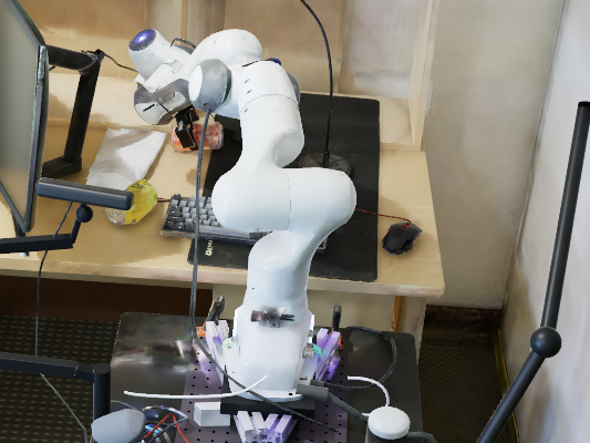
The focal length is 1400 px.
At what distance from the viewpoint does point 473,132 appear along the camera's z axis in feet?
12.218

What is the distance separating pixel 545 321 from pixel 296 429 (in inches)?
20.98

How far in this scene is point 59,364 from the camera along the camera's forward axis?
90.53 inches

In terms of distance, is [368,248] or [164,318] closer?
[164,318]

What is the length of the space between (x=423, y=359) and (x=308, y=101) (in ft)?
2.956

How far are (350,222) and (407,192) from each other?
20.8cm

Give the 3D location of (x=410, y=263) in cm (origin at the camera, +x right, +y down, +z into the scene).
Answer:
(24.8, 8.9, 301.3)

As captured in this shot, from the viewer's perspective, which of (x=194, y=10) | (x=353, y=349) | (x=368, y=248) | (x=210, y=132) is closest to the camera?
(x=353, y=349)

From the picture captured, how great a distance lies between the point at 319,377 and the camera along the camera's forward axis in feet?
8.697

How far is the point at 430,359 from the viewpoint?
13.196 ft

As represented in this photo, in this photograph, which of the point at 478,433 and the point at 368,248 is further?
the point at 478,433

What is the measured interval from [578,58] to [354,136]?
565 millimetres

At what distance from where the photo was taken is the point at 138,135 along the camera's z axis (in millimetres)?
3367

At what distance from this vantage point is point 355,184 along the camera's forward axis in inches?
128.69

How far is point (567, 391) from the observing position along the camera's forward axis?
3218 mm

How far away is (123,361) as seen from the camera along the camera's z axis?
269.2 cm

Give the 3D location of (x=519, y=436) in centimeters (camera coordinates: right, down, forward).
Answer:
(58.9, 56.4, 367.1)

